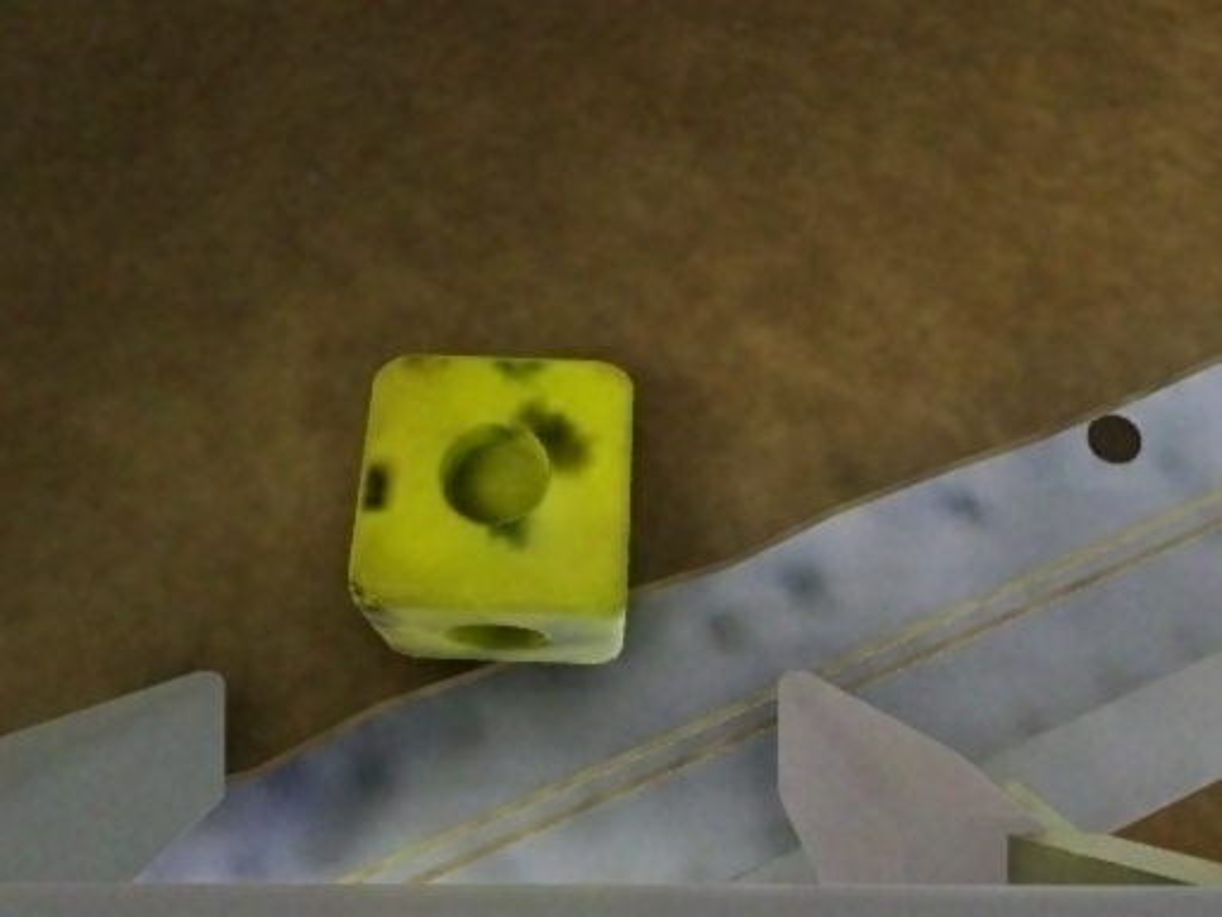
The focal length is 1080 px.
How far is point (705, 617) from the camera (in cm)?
17.3
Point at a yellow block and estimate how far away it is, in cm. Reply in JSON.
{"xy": [442, 514], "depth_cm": 13.9}
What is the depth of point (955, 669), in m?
0.17
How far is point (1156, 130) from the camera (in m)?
0.21
